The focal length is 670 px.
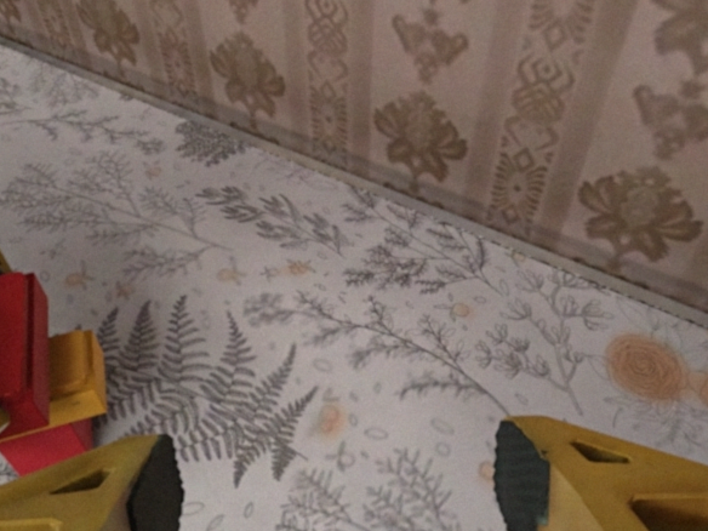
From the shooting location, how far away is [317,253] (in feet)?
1.33

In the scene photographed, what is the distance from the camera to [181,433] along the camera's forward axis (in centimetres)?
33.4

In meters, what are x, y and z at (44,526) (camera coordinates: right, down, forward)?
(-0.031, 0.026, 0.069)

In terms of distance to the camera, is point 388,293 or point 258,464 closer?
point 258,464

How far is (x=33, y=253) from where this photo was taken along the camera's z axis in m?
0.41

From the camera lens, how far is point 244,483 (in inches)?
12.58

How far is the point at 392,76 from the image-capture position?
418mm

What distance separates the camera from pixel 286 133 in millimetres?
510

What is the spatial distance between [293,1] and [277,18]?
22 mm

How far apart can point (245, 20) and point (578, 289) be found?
0.918 feet

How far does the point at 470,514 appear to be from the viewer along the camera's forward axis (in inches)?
12.27

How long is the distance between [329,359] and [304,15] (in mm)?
219

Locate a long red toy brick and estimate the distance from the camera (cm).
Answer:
[3,355], 25.5 cm

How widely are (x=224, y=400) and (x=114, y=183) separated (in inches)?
7.24

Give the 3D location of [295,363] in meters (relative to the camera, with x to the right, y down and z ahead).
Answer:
(-0.031, 0.050, 0.359)

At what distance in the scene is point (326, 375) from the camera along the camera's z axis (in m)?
0.35

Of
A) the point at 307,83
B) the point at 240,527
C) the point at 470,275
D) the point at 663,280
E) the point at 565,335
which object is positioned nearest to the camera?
the point at 240,527

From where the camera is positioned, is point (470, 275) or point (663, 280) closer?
point (470, 275)
